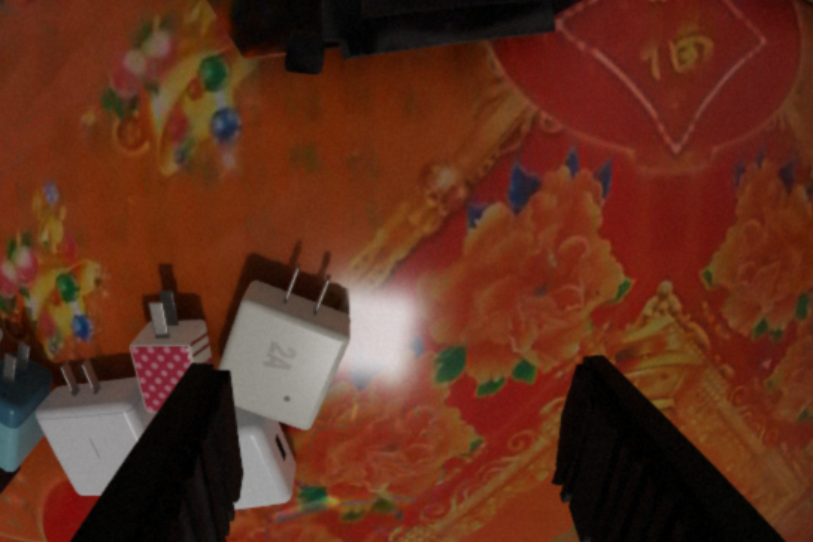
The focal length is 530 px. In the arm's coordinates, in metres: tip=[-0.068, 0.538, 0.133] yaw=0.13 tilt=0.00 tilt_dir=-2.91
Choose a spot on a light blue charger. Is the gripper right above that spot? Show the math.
Light blue charger: pixel (3, 439)
Where the gripper would land: (374, 236)
Error right in the image ≈ -0.172 m
Error up in the image ≈ -0.090 m
Image right, in the arm's axes = (cos(yaw), sin(yaw)) = (cos(0.13), sin(0.13)) = (0.992, 0.130)
Image up, in the arm's axes = (-sin(yaw), cos(yaw)) = (-0.130, 0.992)
Move = error right × image right + error up × image up = -0.172 × (0.992, 0.130) + (-0.090) × (-0.130, 0.992) = (-0.159, -0.112) m
Goal = tip + move = (-0.068, 0.538) + (-0.159, -0.112) = (-0.227, 0.426) m
Distance to move = √((-0.159)² + (-0.112)²) = 0.194 m
Lined up (within 0.02 m)? 0.194 ≥ 0.02, so no
